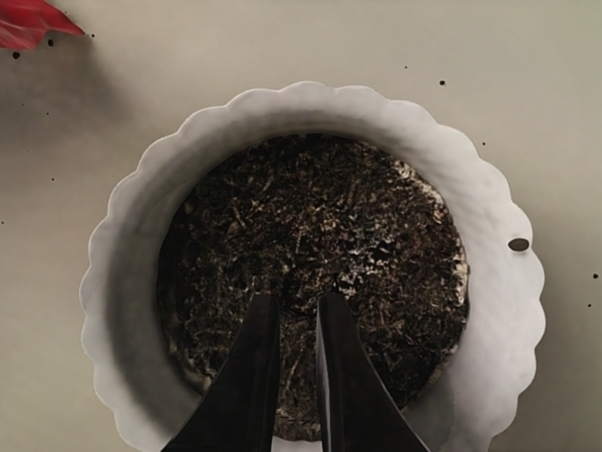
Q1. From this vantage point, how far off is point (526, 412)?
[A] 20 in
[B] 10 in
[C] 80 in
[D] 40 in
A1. B

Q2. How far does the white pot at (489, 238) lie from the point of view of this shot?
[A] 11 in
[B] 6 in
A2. B

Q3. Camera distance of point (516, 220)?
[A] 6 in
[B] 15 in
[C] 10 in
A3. A

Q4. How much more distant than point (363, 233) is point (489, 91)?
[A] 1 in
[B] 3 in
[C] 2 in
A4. C

